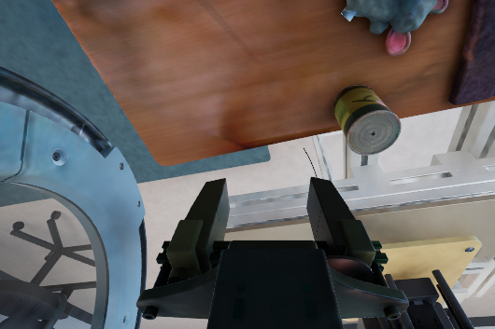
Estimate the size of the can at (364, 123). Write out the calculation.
Real span ≈ 7.1 cm
Edges: (338, 94), (388, 148)
Apparent span = √((388 - 338)² + (148 - 94)²) = 74 px
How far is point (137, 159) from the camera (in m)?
1.219
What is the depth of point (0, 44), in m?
0.862
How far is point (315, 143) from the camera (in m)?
0.890
